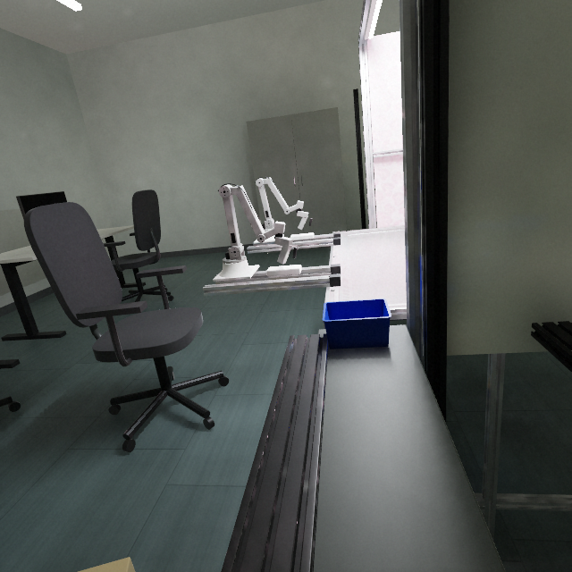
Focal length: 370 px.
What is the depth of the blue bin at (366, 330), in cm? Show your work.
Real span: about 13.5 cm
Edge pixels: (325, 325), (389, 322)
Span in the image = sqrt((389 - 325)^2 + (325 - 322)^2) = 64 px
Depth = focal length * real span / span in the image = 370 * 13.5 / 64 = 78.0 cm
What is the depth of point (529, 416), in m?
1.573
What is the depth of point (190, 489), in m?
1.429
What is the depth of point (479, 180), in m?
0.705
